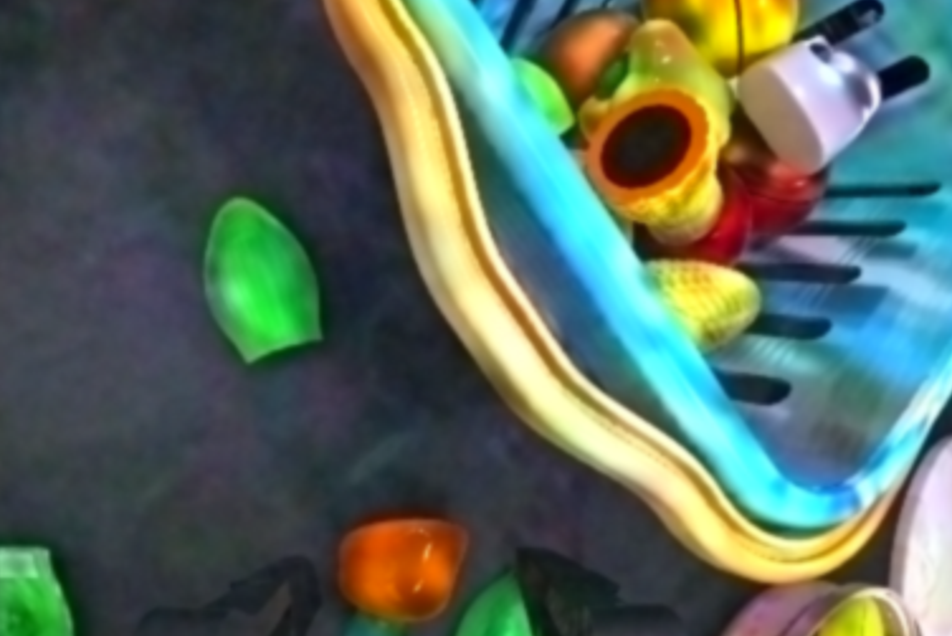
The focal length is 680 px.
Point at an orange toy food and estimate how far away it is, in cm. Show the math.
Position in the image: (406, 573)
Edge pixels: (339, 589), (453, 589)
Size in the image = 453 − 339 = 114 px
Real size ≈ 3.5 cm
Distance from the camera = focal length × real size ÷ size in the image = 680 × 3.5 ÷ 114 = 20.9 cm
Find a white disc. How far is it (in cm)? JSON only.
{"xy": [935, 546], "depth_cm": 31.2}
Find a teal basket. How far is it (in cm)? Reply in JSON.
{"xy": [555, 328], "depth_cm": 13.2}
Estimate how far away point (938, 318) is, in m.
0.159
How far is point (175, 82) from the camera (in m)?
0.210
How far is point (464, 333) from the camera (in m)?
0.110
